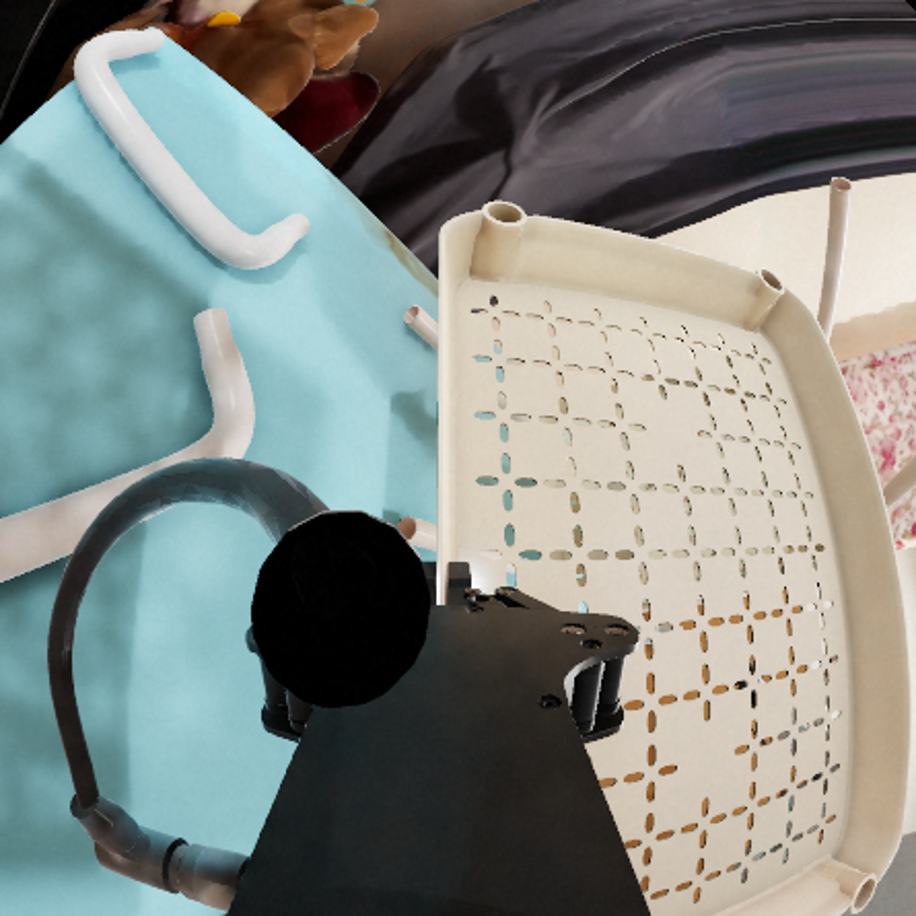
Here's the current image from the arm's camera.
Report the distance the white frame rod seen at <838, 237> lies ahead of the fingertips along the gripper's heading. Use m. A rough figure will do. Answer in a sentence.
To be level with the white frame rod seen at <838, 237>, the gripper must still advance 0.10 m.
Say the move that gets the fingers lined up with the white frame rod seen at <838, 237>. Use m. A rough figure will do. Answer in a sentence.
To point right at the white frame rod seen at <838, 237>, I need to shift 0.31 m to the right and 0.22 m up.
